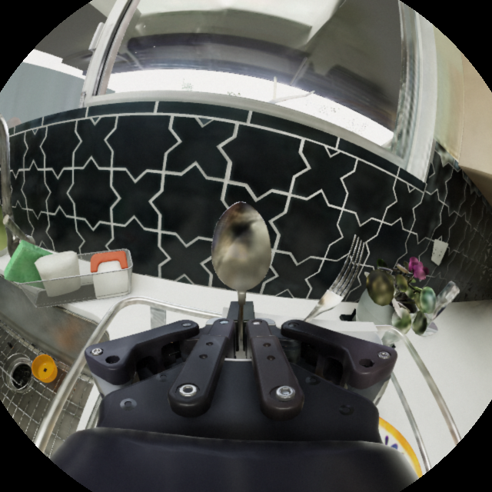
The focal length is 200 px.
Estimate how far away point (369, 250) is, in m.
0.376
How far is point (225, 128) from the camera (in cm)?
27.1
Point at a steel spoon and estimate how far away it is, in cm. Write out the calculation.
Location: (250, 266)
Edges: (215, 270), (268, 270)
Size in the image = 268 - 215 = 53 px
True size ≈ 3.5 cm
Depth = focal length × true size / size in the image = 200 × 3.5 / 53 = 13.2 cm
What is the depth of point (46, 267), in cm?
18.7
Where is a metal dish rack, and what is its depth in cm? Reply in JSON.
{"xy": [81, 361], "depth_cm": 8.6}
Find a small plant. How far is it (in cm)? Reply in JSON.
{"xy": [395, 314], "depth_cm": 24.0}
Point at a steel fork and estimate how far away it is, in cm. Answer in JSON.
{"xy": [331, 301], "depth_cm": 14.5}
